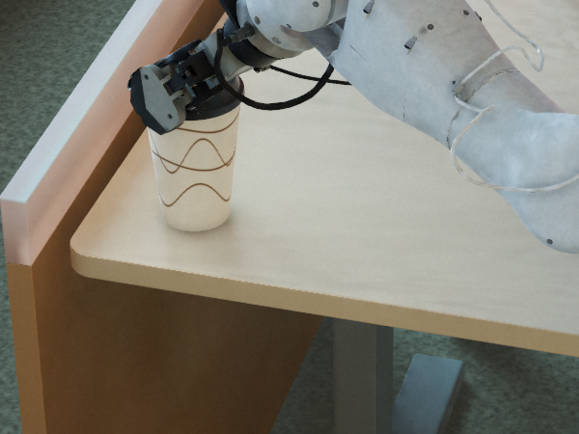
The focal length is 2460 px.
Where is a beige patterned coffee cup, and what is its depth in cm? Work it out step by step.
Position in the image: (178, 158)
Edges: (156, 178), (234, 165)
Apparent size = √((234 − 156)² + (178 − 165)²) = 79 px
True size ≈ 7.2 cm
Distance = focal length × true size / apparent size = 2460 × 7.2 / 79 = 224.2 cm
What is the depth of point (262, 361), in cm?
310.4
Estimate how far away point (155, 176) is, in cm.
224.6
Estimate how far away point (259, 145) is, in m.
2.38
